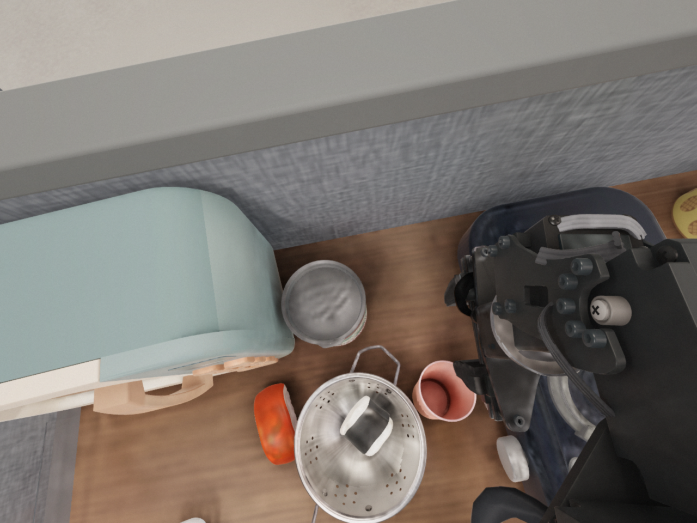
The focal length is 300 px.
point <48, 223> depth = 16.3 cm
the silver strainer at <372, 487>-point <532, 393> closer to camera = point <532, 393>
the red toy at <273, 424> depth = 23.6 cm
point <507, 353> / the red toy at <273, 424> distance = 19.4 cm
